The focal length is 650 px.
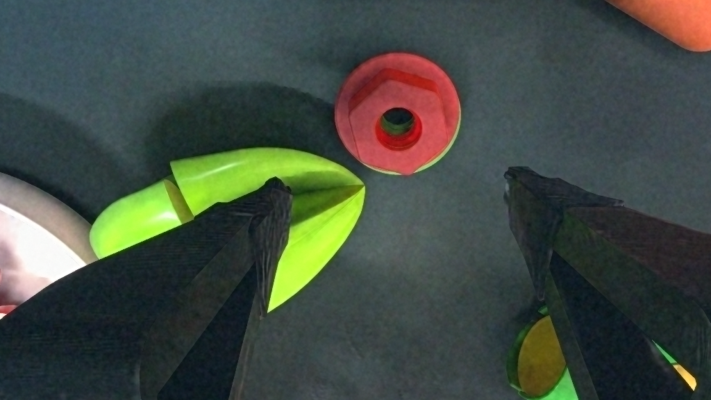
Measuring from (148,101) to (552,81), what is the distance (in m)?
0.12

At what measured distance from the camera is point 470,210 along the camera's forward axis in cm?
20.9

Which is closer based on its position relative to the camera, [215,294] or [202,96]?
[215,294]

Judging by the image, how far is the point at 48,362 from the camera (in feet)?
0.25

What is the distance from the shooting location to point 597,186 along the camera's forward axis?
20.5 cm

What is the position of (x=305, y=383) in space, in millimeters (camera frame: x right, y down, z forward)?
(-19, 69, 244)

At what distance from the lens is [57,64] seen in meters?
0.19

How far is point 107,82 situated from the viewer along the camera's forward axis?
0.631 feet

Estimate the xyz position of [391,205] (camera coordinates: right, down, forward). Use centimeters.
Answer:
(1.2, 0.2, 20.9)

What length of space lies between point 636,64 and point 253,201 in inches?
4.85

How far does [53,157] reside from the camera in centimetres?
20.4

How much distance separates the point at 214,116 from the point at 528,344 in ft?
0.41

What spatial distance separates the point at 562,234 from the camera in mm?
121

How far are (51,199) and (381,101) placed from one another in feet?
0.33

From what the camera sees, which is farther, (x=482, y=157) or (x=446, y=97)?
(x=482, y=157)

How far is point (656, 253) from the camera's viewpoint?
0.310 feet
